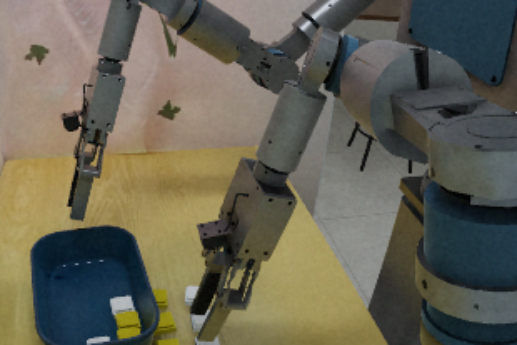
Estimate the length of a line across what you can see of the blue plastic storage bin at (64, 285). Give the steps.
True size ≈ 16.2 cm
Opposite edges: (33, 304), (151, 288)
Size in pixels = √((151 − 33)² + (304 − 288)²) = 119 px
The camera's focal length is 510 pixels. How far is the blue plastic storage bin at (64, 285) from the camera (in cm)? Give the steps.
Depth = focal length × true size ÷ size in pixels = 510 × 16.2 ÷ 119 = 69.4 cm
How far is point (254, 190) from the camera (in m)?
0.526
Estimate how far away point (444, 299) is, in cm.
19.6
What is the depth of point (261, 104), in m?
1.153
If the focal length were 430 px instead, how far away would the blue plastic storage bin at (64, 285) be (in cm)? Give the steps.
Depth = focal length × true size ÷ size in pixels = 430 × 16.2 ÷ 119 = 58.5 cm
